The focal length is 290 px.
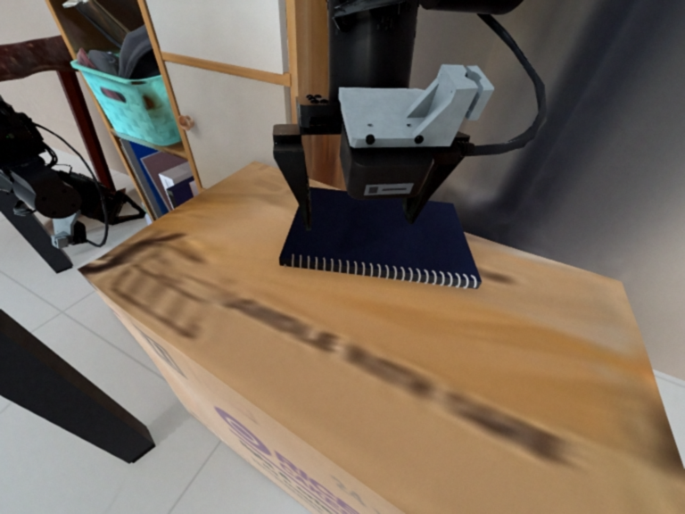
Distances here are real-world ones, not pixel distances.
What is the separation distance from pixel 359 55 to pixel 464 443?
0.863ft

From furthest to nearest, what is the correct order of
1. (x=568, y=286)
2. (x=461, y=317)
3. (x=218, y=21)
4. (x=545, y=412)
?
(x=218, y=21) → (x=568, y=286) → (x=461, y=317) → (x=545, y=412)

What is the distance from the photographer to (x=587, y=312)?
0.293 meters

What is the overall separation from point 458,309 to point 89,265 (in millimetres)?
380

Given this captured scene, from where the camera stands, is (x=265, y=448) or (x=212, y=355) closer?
(x=212, y=355)

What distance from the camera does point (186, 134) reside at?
0.540m

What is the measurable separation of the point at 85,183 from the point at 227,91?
33.1 cm

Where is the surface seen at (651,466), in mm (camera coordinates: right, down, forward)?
(212, 144, 196)

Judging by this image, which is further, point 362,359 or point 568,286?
point 568,286

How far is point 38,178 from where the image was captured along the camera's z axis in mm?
404

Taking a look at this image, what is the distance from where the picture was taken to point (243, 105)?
1.460 feet

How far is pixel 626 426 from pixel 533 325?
0.301ft

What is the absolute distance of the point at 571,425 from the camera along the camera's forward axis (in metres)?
0.212

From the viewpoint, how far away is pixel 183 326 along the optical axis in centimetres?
24.9

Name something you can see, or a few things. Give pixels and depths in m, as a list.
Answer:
- teal plastic basket [152,108]: 0.543 m

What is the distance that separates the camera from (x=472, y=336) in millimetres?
262

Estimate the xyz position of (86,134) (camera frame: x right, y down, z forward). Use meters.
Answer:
(-0.831, -0.397, 0.924)

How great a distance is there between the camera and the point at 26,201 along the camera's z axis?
42.0 cm
